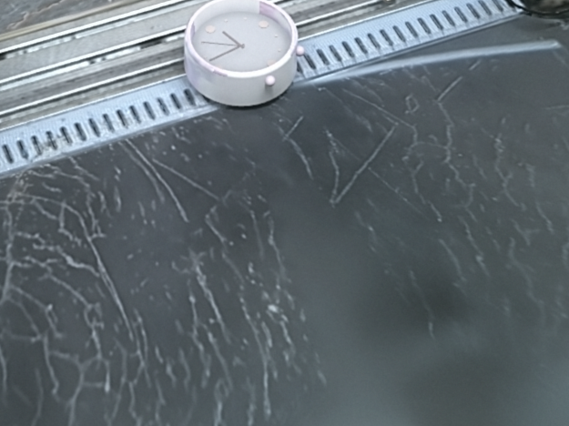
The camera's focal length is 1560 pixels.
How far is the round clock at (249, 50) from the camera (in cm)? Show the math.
True size: about 8.9 cm
Opposite edges: (184, 50), (304, 50)
Size in the image = 304 - 184 = 120 px
Distance = focal length * true size / size in the image = 1560 * 8.9 / 120 = 115.7 cm
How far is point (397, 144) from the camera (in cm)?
114.0
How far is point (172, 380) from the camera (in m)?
1.002
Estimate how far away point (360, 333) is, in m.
1.026
